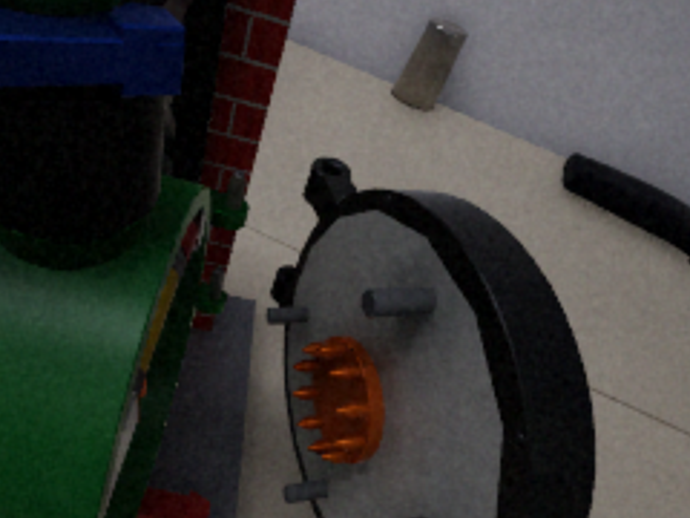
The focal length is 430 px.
The distance from the camera to the round black-rimmed panel at pixel (x=415, y=464) comes out to 80 millimetres.
The Euclidean distance from the black drawstring pouch at pixel (x=677, y=223) to the round black-rimmed panel at pixel (x=415, y=464) measures 567 millimetres.
In camera coordinates, the case at pixel (x=12, y=493) has a depth of 45 millimetres.
The distance from the camera to the surface at (x=610, y=87) is 621 millimetres.
In this image, the depth of the black drawstring pouch at pixel (x=677, y=223) is roughly 551 millimetres.
The camera sees the wall at pixel (x=248, y=56) at a depth of 137 millimetres.
From the viewpoint of this photo, the surface at (x=150, y=254) is 62 millimetres away.
In this photo, of the surface at (x=355, y=395) and the surface at (x=127, y=341), the more distant one is the surface at (x=355, y=395).
